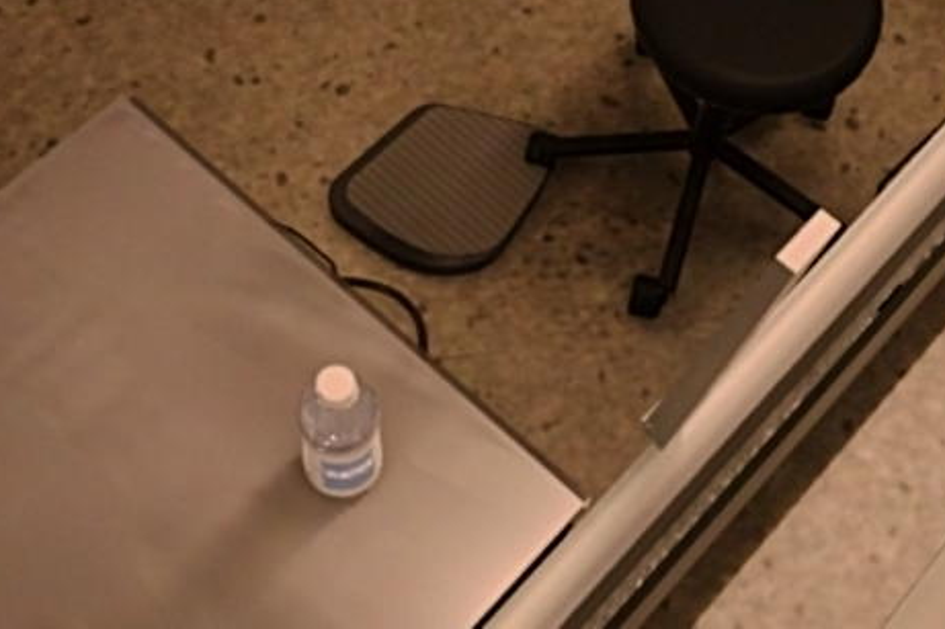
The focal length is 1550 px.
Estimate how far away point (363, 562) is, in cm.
133.0
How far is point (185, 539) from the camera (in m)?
1.322
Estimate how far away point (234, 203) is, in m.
1.465
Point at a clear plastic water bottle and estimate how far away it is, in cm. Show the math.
Position in the image: (331, 435)
Edges: (301, 437), (378, 434)
Apparent size = √((378 − 301)² + (437 − 434)²) = 77 px
True size ≈ 6.1 cm
Distance from the camera = focal length × true size / apparent size = 1550 × 6.1 / 77 = 122.8 cm
